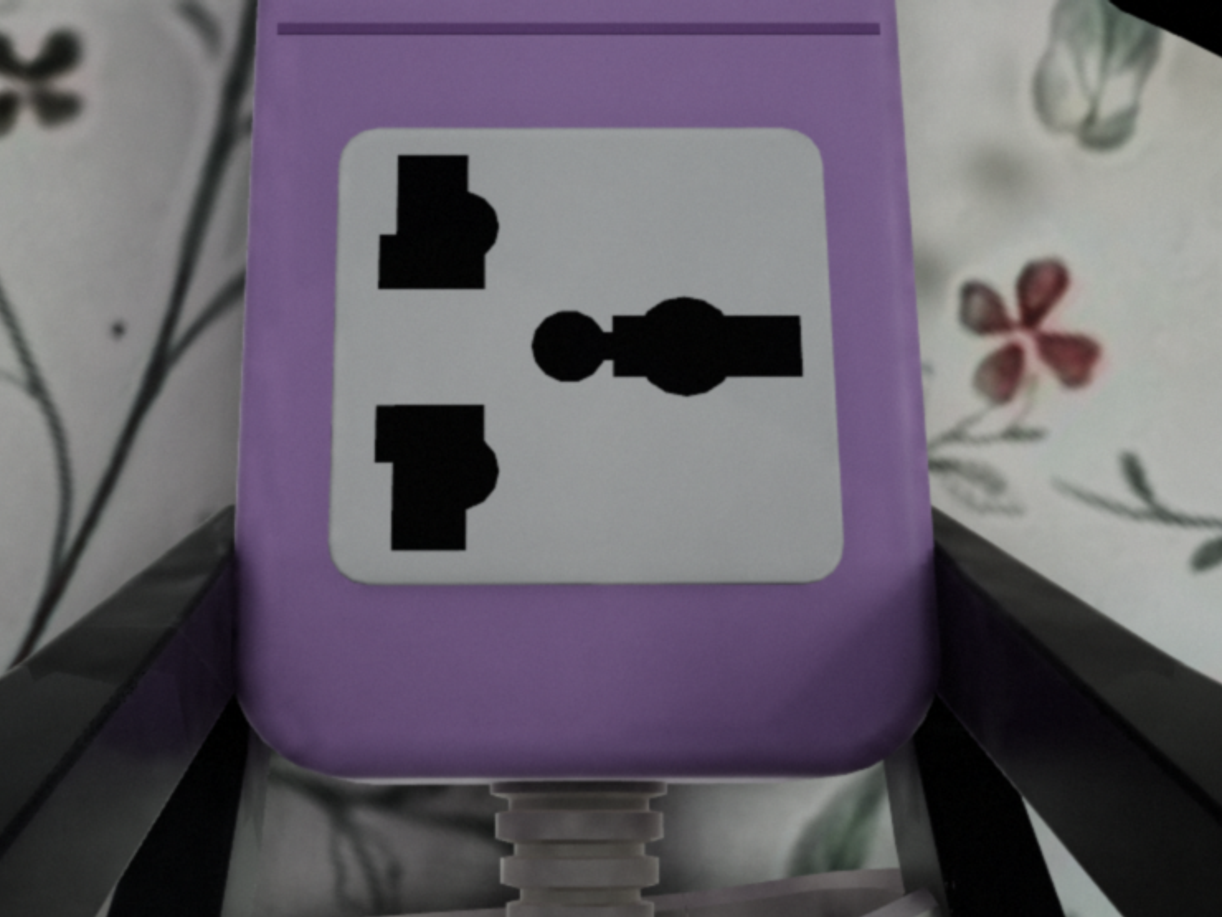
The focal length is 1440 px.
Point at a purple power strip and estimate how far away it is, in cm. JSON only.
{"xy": [519, 440], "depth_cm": 9.8}
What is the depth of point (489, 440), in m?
0.098
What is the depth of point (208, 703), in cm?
9.1
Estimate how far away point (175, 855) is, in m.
0.098
